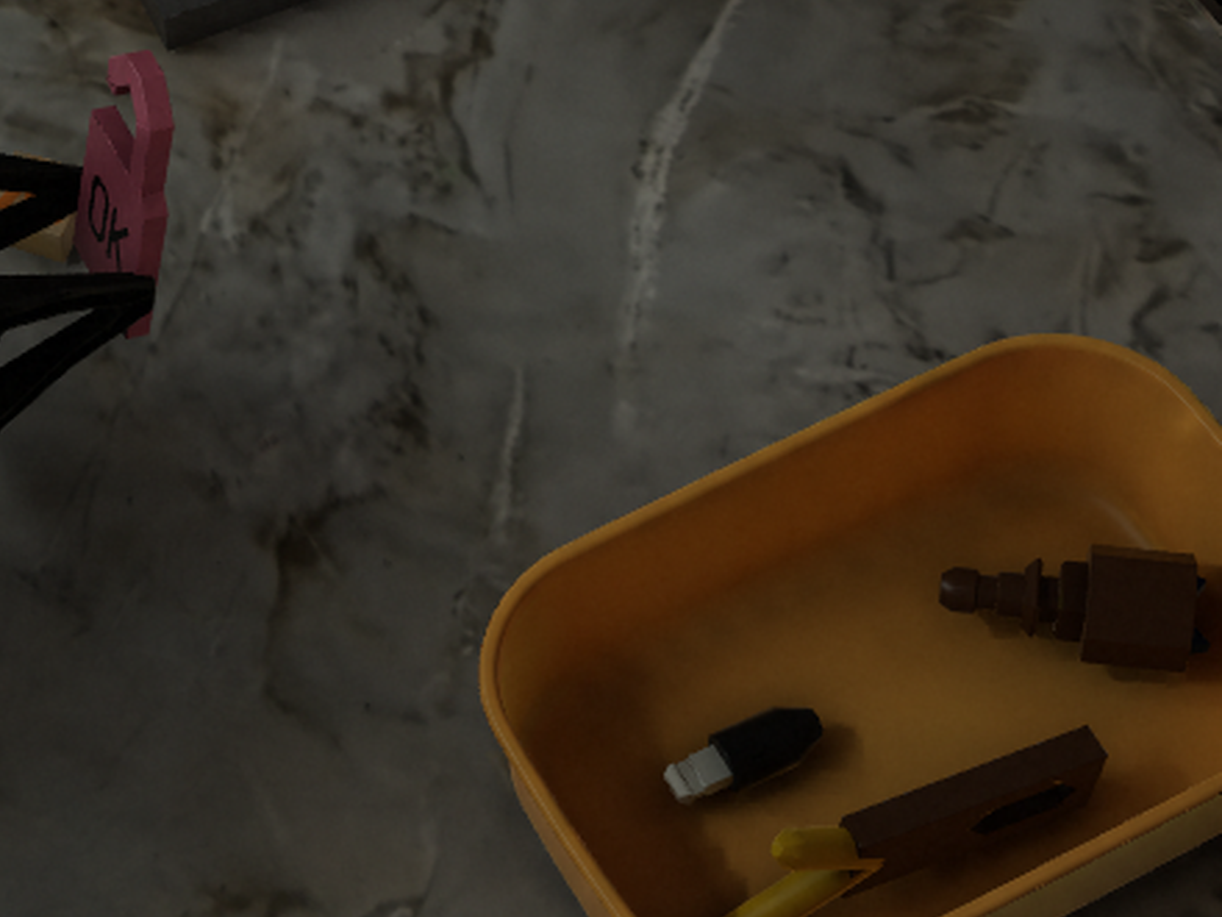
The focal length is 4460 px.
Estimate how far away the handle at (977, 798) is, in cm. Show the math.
Physical size ~ 11.0 cm
Endpoints: (764, 890), (1102, 746)
Size in pixels = sqrt((1102 - 764)**2 + (890 - 746)**2) = 367 px
Depth = focal length * physical size / size in pixels = 4460 * 11.0 / 367 = 133.7 cm
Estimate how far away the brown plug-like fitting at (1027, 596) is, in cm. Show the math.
Physical size ~ 7.7 cm
Endpoints: (938, 588), (1193, 613)
Size in pixels = sqrt((1193 - 938)**2 + (613 - 588)**2) = 256 px
Depth = focal length * physical size / size in pixels = 4460 * 7.7 / 256 = 134.1 cm
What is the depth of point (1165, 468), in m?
1.374
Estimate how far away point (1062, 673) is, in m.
1.372
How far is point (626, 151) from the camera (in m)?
1.496
